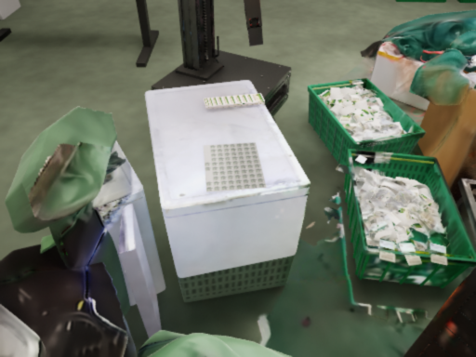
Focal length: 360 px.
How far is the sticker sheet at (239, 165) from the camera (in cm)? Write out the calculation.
True span ~ 15.4 cm
Opposite edges: (204, 168), (261, 164)
Span in pixels = sqrt((261 - 204)**2 + (168 - 164)**2) = 57 px
Depth = focal length * true span / span in pixels = 360 * 15.4 / 57 = 97.3 cm
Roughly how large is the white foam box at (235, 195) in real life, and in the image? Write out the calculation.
True span ~ 64.1 cm
Opposite edges: (213, 83), (249, 263)
Span in pixels = sqrt((249 - 213)**2 + (263 - 83)**2) = 184 px
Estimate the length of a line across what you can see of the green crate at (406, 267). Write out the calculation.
True span ~ 58.9 cm
Opposite edges: (395, 153), (419, 285)
Span in pixels = sqrt((419 - 395)**2 + (285 - 153)**2) = 134 px
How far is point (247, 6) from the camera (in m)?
0.932
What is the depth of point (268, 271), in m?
1.308
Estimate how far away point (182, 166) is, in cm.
98.6
